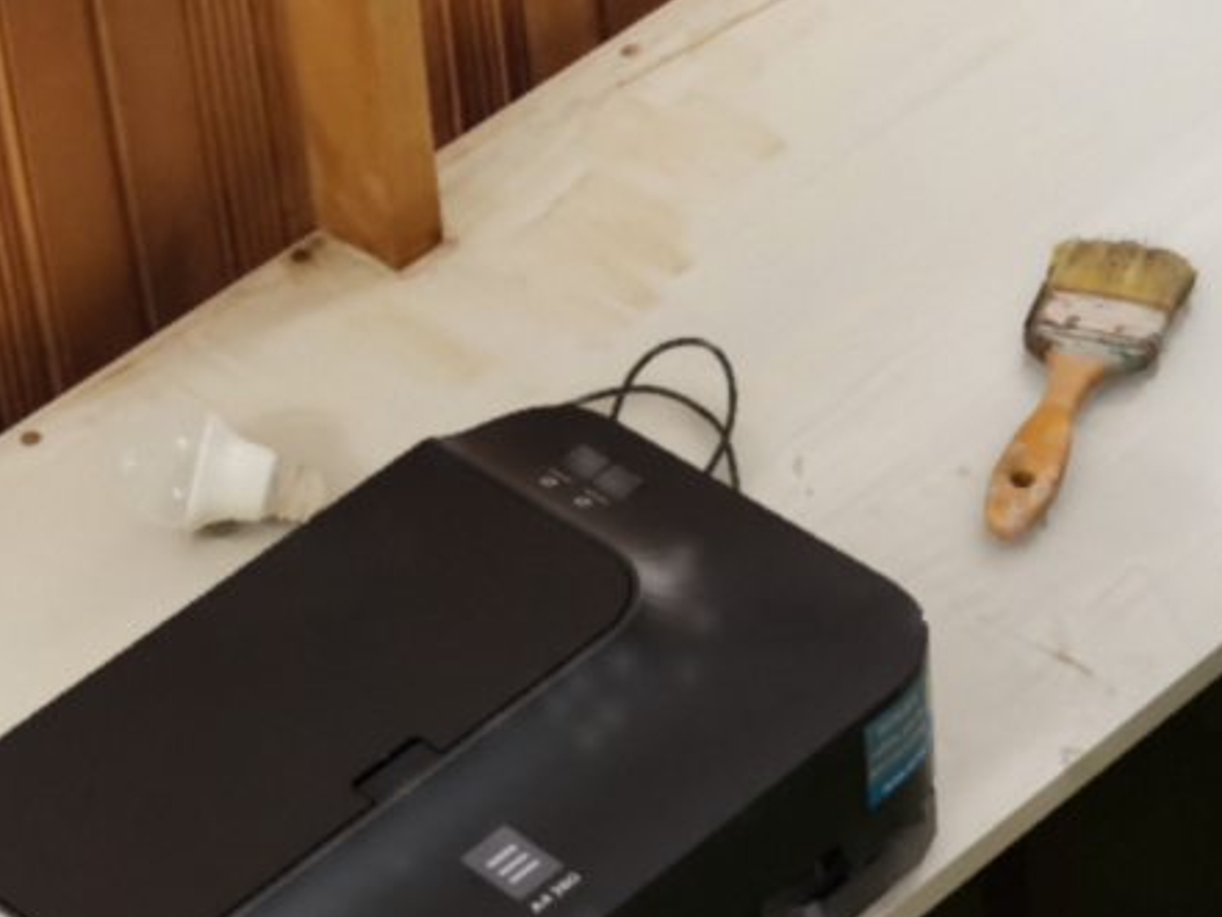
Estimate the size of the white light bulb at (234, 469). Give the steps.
Actual size ~ 8.9 cm
Edges: (114, 469), (315, 469)
Size in pixels = 315 - 114 = 201 px
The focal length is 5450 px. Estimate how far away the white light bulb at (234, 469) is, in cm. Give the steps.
Distance from the camera = focal length * actual size / size in pixels = 5450 * 8.9 / 201 = 241.3 cm
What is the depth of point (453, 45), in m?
2.649
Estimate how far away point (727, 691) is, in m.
2.155
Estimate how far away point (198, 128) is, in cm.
253.2
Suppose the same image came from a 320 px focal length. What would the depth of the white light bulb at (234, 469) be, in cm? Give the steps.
Distance from the camera = focal length * actual size / size in pixels = 320 * 8.9 / 201 = 14.2 cm
